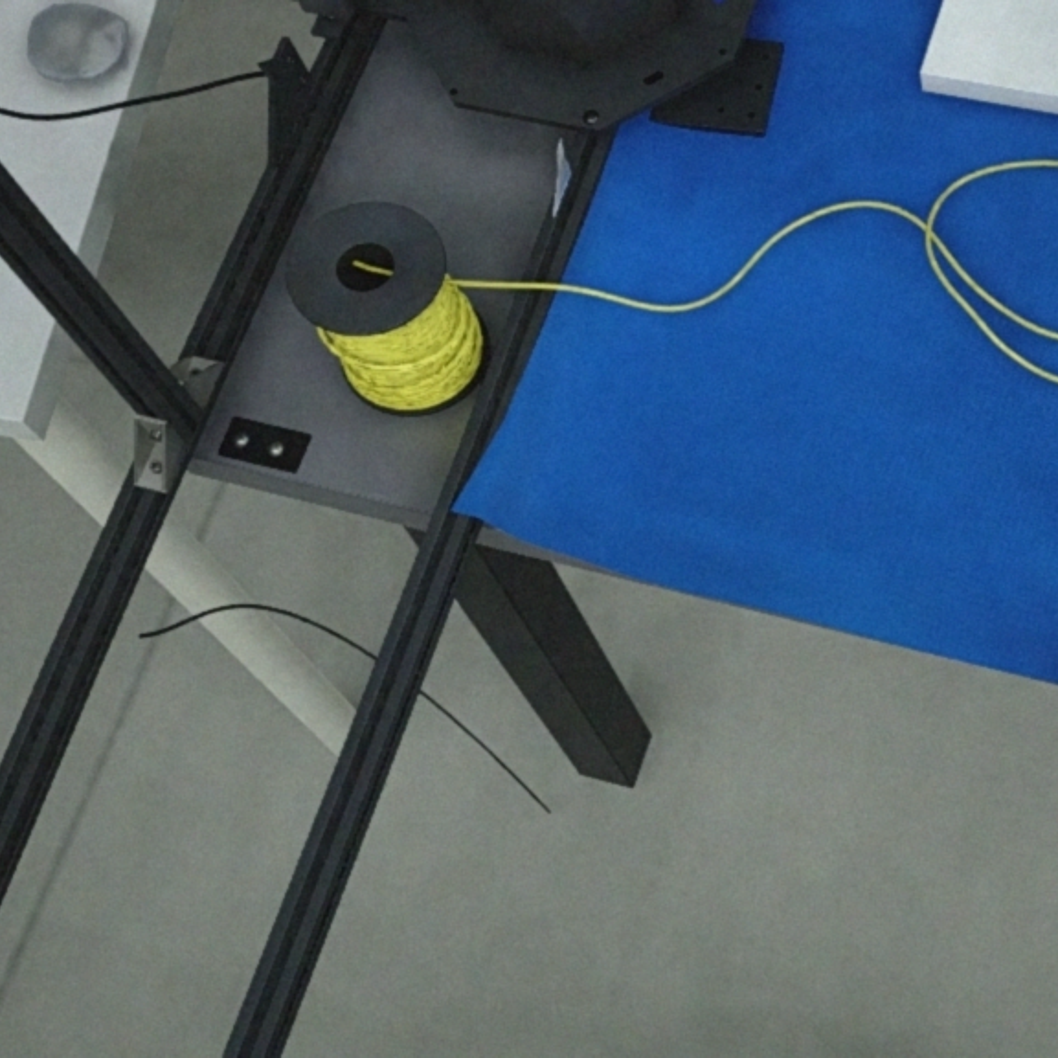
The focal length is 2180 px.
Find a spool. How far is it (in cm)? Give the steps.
Position in the image: (399, 366)
Endpoints: (334, 209), (440, 411)
Apparent size = √((440 − 334)² + (411 − 209)²) = 228 px
Physical size ≈ 11.8 cm
Distance = focal length × physical size / apparent size = 2180 × 11.8 / 228 = 112.8 cm
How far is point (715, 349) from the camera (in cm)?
113.4
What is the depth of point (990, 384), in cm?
110.4
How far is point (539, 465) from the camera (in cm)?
111.3
